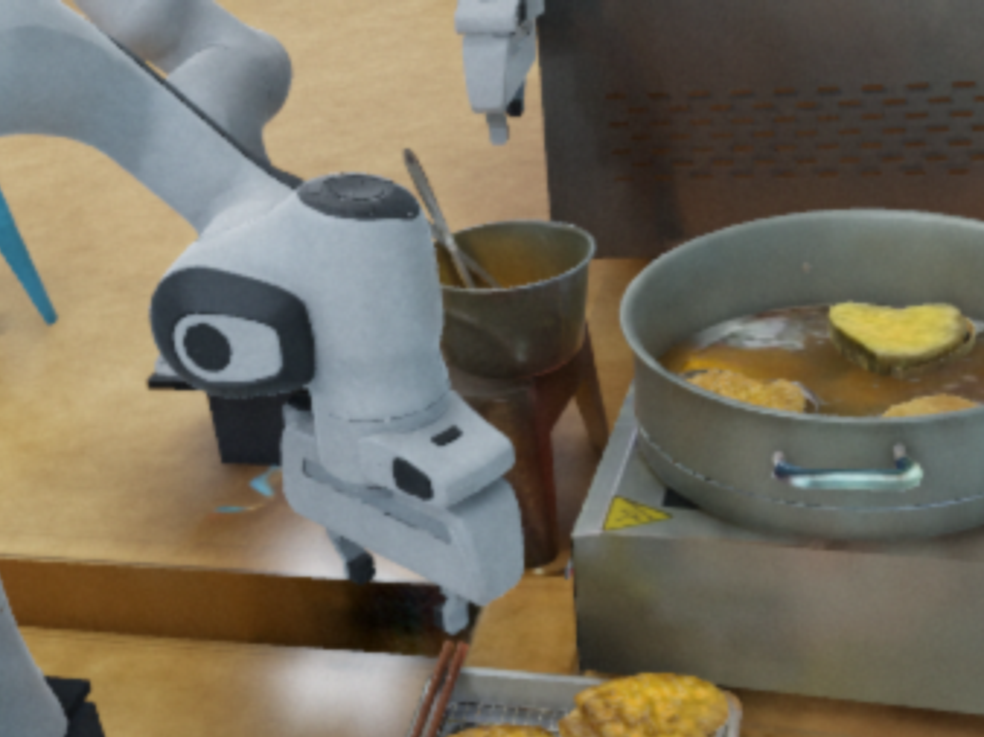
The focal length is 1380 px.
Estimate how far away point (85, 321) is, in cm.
227.3
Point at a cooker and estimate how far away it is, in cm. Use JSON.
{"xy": [956, 610], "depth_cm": 117.0}
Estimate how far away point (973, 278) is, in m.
1.382
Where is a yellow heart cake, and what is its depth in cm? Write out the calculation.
Location: (909, 345)
Opposite edges: (830, 339), (963, 339)
Span in the image = 963 - 830 = 133 px
Real span: about 12.4 cm
Depth = focal length * real span / span in the image = 1380 * 12.4 / 133 = 128.7 cm
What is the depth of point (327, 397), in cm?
84.8
